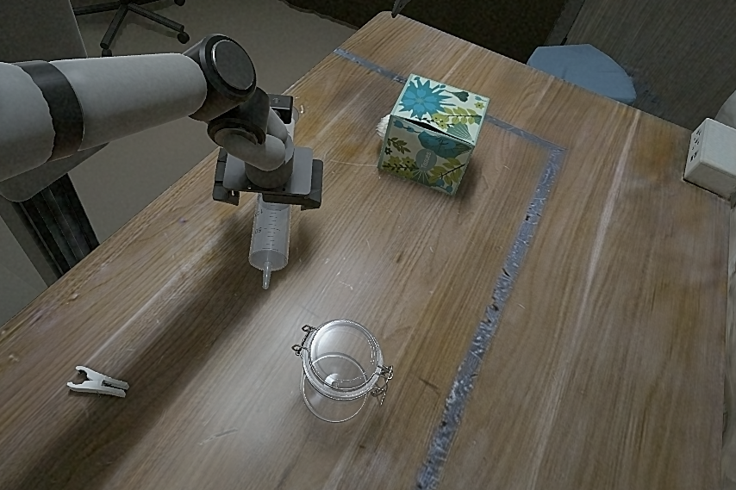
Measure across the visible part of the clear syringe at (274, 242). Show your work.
True size: about 4.6 cm
Opposite edges: (251, 239), (288, 244)
Size in the image = sqrt((288 - 251)^2 + (244 - 239)^2) = 37 px
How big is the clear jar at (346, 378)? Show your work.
True size: about 10.7 cm
Opposite edges: (334, 319), (354, 416)
Size in the image = sqrt((354 - 334)^2 + (416 - 319)^2) = 99 px
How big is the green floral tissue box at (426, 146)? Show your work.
True size: about 15.5 cm
Opposite edges: (415, 182), (447, 85)
Size in the image = sqrt((447 - 415)^2 + (182 - 85)^2) = 102 px
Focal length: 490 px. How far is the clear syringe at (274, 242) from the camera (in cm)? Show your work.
Distance = focal length * true size / size in the image = 490 * 4.6 / 37 = 60.9 cm
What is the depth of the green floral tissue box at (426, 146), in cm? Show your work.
Distance = focal length * true size / size in the image = 490 * 15.5 / 102 = 74.5 cm
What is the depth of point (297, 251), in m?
0.65
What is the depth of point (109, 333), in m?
0.56
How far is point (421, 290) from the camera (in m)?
0.63
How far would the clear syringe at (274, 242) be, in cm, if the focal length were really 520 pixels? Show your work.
Distance = focal length * true size / size in the image = 520 * 4.6 / 37 = 64.6 cm
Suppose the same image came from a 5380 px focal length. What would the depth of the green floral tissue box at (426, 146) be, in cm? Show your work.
Distance = focal length * true size / size in the image = 5380 * 15.5 / 102 = 817.5 cm
